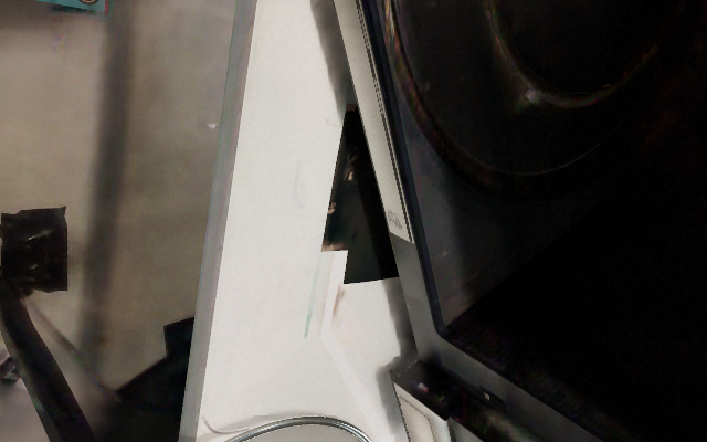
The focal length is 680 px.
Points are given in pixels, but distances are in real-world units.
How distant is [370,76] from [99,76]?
82.6 centimetres

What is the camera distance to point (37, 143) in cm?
106.4

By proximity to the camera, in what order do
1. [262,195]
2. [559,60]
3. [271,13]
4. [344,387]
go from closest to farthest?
[271,13] → [262,195] → [559,60] → [344,387]

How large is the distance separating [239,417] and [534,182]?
0.28 meters

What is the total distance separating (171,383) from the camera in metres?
1.37

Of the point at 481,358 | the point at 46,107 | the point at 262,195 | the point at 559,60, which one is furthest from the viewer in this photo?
the point at 46,107

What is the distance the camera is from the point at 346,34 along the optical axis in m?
0.39

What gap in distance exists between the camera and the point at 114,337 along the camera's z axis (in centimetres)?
125.8

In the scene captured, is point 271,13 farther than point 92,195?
No

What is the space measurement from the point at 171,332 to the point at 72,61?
543 mm

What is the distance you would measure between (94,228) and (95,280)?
0.320ft

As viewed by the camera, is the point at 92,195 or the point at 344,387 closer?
the point at 344,387

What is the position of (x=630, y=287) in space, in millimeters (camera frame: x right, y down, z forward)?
(196, 47, 484)

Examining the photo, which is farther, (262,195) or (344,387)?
(344,387)

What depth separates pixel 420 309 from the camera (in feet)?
1.61

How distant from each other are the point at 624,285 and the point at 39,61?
905mm

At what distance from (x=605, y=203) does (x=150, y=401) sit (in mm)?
1063

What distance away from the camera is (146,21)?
3.622ft

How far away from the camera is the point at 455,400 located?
49.4cm

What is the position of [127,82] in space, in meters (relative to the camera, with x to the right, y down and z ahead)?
(-0.370, -0.227, 1.118)

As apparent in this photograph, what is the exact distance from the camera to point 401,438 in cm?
60.9

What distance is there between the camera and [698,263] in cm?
48.8

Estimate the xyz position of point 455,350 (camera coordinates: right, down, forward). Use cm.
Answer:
(7.2, 9.1, 48.0)
